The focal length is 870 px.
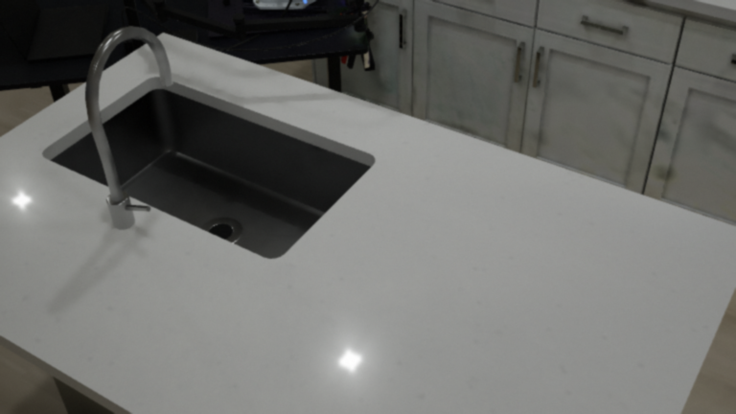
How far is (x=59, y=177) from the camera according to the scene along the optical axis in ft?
6.499

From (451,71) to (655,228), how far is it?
153.2 centimetres

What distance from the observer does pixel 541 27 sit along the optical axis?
2.889 meters

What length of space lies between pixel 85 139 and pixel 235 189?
396 mm

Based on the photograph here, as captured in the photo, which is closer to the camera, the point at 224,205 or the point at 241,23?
the point at 241,23

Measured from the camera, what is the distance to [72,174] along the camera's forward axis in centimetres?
198.8

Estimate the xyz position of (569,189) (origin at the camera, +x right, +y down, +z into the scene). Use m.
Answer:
(0.441, -0.039, 1.910)

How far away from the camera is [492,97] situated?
3180 mm

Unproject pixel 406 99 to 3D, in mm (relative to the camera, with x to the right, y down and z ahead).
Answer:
(151, -420, 3402)

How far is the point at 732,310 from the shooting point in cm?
289.0

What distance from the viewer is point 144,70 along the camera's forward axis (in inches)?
91.24

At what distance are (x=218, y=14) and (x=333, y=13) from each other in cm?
37.8

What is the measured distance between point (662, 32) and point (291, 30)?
1148 millimetres

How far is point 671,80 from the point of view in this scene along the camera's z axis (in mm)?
2745

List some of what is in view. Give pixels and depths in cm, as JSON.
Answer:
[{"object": "drawer", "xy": [573, 20], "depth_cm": 281.1}]

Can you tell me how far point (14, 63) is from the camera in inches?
106.41

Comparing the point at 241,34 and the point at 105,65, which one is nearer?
the point at 241,34

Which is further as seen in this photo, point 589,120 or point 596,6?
point 589,120
